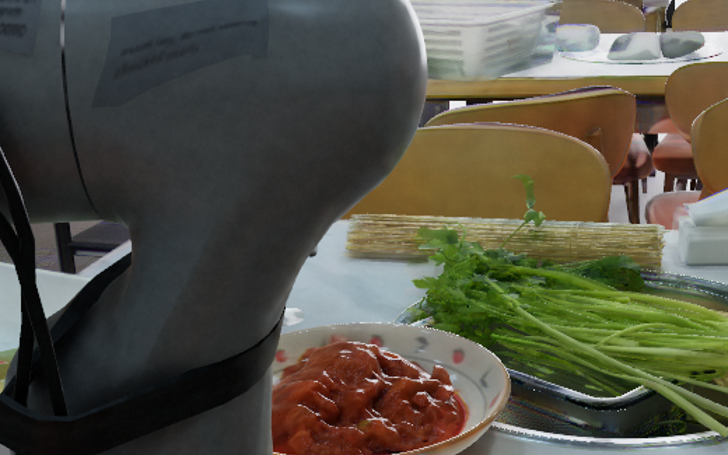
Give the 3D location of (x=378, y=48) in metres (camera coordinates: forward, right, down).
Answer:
(0.381, 0.005, -0.064)

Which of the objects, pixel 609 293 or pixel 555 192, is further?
pixel 555 192

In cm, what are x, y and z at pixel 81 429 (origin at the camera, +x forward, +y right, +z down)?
(37.6, -9.8, 7.0)

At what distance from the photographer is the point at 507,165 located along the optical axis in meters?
1.562

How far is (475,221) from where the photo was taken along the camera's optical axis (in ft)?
4.070

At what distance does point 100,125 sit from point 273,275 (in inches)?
3.44

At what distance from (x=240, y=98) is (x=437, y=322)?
671 mm

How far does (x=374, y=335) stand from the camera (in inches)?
36.74

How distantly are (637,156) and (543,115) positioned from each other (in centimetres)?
121.3

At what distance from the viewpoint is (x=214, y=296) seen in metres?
0.398

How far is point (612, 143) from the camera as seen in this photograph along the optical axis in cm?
183.5

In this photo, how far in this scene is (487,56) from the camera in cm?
235.5

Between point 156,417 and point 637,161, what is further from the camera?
point 637,161

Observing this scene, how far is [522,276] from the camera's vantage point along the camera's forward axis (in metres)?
1.042

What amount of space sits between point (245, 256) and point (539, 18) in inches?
85.67

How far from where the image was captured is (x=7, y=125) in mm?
374

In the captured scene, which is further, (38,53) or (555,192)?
(555,192)
